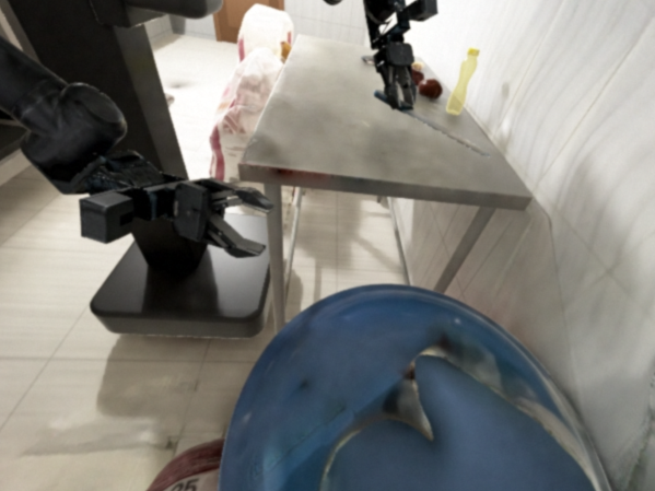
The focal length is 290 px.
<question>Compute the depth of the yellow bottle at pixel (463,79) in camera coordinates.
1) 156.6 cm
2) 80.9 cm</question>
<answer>2</answer>
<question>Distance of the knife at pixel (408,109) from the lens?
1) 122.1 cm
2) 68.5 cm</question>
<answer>2</answer>
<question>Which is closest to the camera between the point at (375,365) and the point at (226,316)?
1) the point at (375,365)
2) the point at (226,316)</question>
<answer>1</answer>
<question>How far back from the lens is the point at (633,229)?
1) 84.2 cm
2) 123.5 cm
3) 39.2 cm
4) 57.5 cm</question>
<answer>3</answer>
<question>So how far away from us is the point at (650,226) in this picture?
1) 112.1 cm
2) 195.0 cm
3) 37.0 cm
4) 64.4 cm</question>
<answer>3</answer>
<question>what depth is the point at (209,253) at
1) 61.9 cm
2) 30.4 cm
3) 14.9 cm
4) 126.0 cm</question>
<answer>4</answer>
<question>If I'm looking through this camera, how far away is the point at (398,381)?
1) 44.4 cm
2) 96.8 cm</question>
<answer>1</answer>
